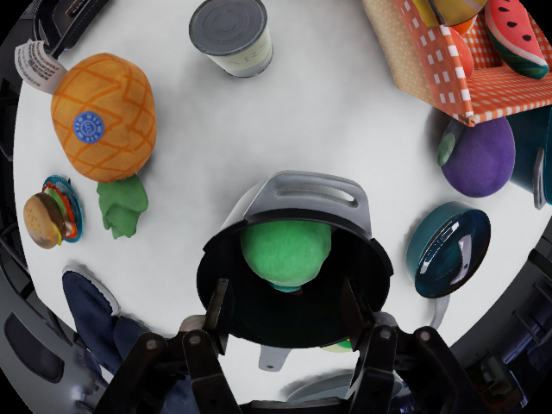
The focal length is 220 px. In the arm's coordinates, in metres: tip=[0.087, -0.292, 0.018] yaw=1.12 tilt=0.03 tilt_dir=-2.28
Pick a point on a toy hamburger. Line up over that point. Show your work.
Toy hamburger: pixel (52, 214)
Spot straight below the gripper: (287, 277)
Offset right in the picture ~ -0.259 m
Offset up in the picture ~ 0.023 m
Picture right, in the arm's axes = (cos(yaw), sin(yaw)) = (cos(1.12), sin(1.12)) = (0.436, 0.900)
Picture up, in the arm's axes = (-sin(yaw), cos(yaw)) = (-0.900, 0.436)
Move = offset right * picture right + offset up * picture up = -0.259 * (0.436, 0.900) + 0.023 * (-0.900, 0.436) = (-0.134, -0.223) m
Goal = tip + move = (0.087, -0.292) + (-0.134, -0.223) = (-0.047, -0.515) m
Length of the move = sqrt((-0.134)**2 + (-0.223)**2) = 0.260 m
Lined up to begin with (within 0.02 m)? 0.260 >= 0.02, so no
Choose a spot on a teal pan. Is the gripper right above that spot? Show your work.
Teal pan: pixel (435, 220)
Spot straight below the gripper: (287, 277)
Offset right in the picture ~ 0.142 m
Offset up in the picture ~ 0.014 m
Picture right, in the arm's axes = (cos(yaw), sin(yaw)) = (cos(1.12), sin(1.12)) = (0.436, 0.900)
Picture up, in the arm's axes = (-sin(yaw), cos(yaw)) = (-0.900, 0.436)
Move = offset right * picture right + offset up * picture up = 0.142 * (0.436, 0.900) + 0.014 * (-0.900, 0.436) = (0.049, 0.134) m
Goal = tip + move = (0.087, -0.292) + (0.049, 0.134) = (0.136, -0.158) m
Length of the move = sqrt(0.049**2 + 0.134**2) = 0.143 m
Lined up (within 0.02 m)? 0.143 >= 0.02, so no
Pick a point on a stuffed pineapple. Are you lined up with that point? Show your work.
Stuffed pineapple: pixel (103, 85)
Spot straight below the gripper: (287, 277)
Offset right in the picture ~ -0.104 m
Offset up in the picture ~ 0.122 m
Picture right, in the arm's axes = (cos(yaw), sin(yaw)) = (cos(1.12), sin(1.12)) = (0.436, 0.900)
Picture up, in the arm's axes = (-sin(yaw), cos(yaw)) = (-0.900, 0.436)
Move = offset right * picture right + offset up * picture up = -0.104 * (0.436, 0.900) + 0.122 * (-0.900, 0.436) = (-0.155, -0.040) m
Goal = tip + move = (0.087, -0.292) + (-0.155, -0.040) = (-0.068, -0.332) m
Length of the move = sqrt((-0.155)**2 + (-0.040)**2) = 0.160 m
Lined up (within 0.02 m)? 0.160 >= 0.02, so no
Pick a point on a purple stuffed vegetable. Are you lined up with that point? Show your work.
Purple stuffed vegetable: pixel (490, 153)
Spot straight below the gripper: (287, 277)
Offset right in the picture ~ 0.151 m
Offset up in the picture ~ 0.087 m
Picture right, in the arm's axes = (cos(yaw), sin(yaw)) = (cos(1.12), sin(1.12)) = (0.436, 0.900)
Picture up, in the arm's axes = (-sin(yaw), cos(yaw)) = (-0.900, 0.436)
Move = offset right * picture right + offset up * picture up = 0.151 * (0.436, 0.900) + 0.087 * (-0.900, 0.436) = (-0.012, 0.174) m
Goal = tip + move = (0.087, -0.292) + (-0.012, 0.174) = (0.075, -0.118) m
Length of the move = sqrt((-0.012)**2 + 0.174**2) = 0.174 m
Lined up (within 0.02 m)? 0.174 >= 0.02, so no
